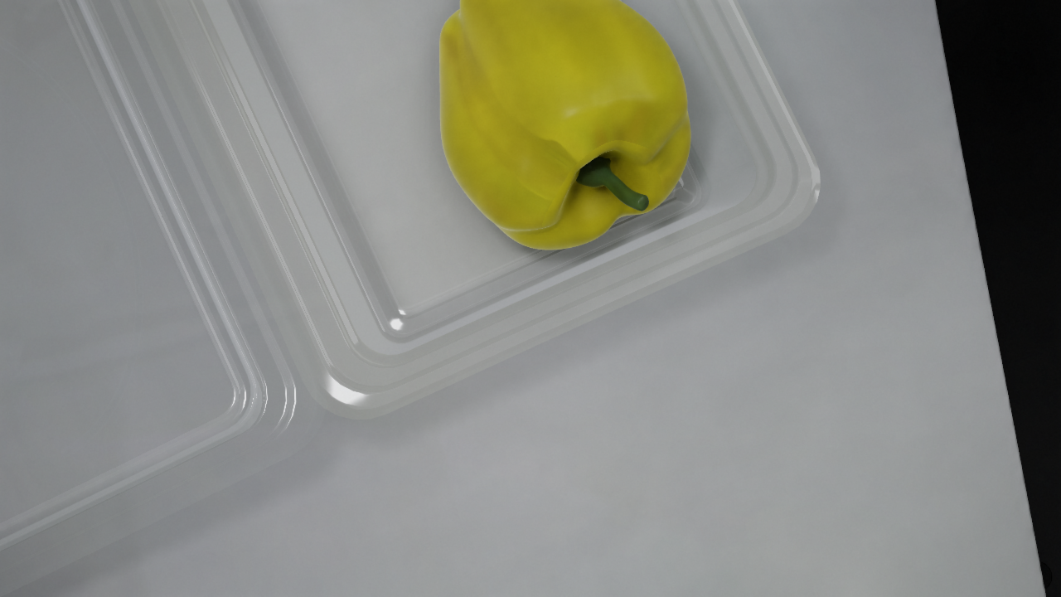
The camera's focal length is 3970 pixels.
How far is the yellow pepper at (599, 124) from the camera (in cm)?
127.0
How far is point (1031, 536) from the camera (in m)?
1.288
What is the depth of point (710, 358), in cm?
129.6
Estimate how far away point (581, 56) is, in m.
1.236
